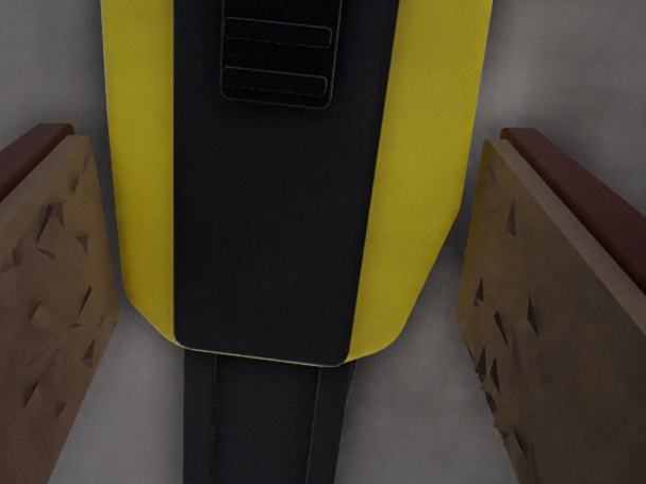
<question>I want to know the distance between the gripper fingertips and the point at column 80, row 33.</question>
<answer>34 mm</answer>
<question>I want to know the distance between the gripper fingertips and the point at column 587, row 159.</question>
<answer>36 mm</answer>
